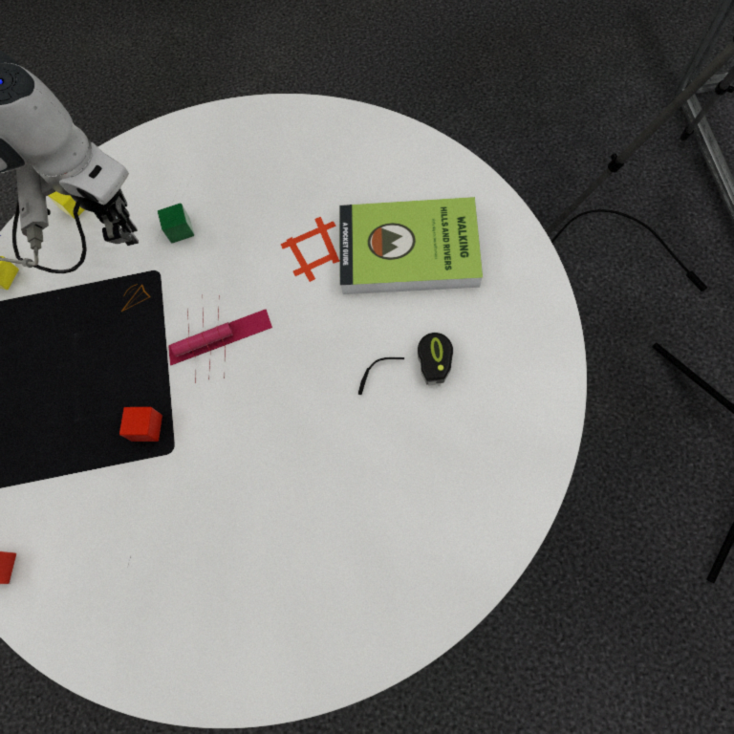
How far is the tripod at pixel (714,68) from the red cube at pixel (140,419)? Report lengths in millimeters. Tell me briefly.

Approximately 1431mm.

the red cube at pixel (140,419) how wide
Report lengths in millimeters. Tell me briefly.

63mm, roughly.

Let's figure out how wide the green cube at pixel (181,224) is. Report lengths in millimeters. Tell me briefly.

59mm wide.

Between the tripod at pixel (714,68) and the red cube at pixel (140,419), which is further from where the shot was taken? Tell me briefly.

the tripod

